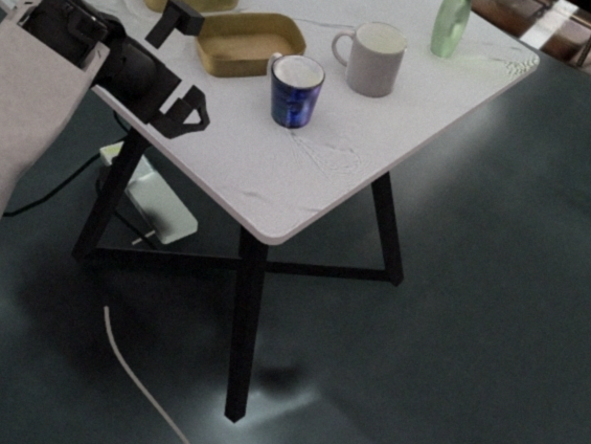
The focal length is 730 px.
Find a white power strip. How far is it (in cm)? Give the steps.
Location: (164, 201)
Edge pixels: (142, 215), (172, 190)
Size in pixels = √((172 - 142)² + (215 - 190)²) = 39 px
Actual size ≈ 9.9 cm
Distance from the camera = focal length · actual size / size in pixels = 730 · 9.9 / 39 = 185.3 cm
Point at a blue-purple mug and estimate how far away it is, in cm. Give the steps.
Location: (303, 74)
Edge pixels: (290, 128), (297, 54)
Size in pixels = √((297 - 290)² + (128 - 54)²) = 74 px
Actual size ≈ 10.9 cm
Distance from the camera = focal length · actual size / size in pixels = 730 · 10.9 / 74 = 107.5 cm
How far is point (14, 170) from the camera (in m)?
0.64
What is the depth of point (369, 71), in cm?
115.9
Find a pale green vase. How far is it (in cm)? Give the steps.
Location: (446, 22)
Edge pixels: (436, 17), (465, 27)
Size in pixels = √((465 - 436)² + (27 - 17)²) = 31 px
Actual size ≈ 5.4 cm
Distance from the camera = focal length · actual size / size in pixels = 730 · 5.4 / 31 = 127.2 cm
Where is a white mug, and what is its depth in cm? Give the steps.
Location: (388, 45)
Edge pixels: (331, 46), (400, 67)
Size in pixels = √((400 - 331)² + (67 - 46)²) = 72 px
Actual size ≈ 11.8 cm
Distance from the camera = focal length · actual size / size in pixels = 730 · 11.8 / 72 = 119.6 cm
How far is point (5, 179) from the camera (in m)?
0.63
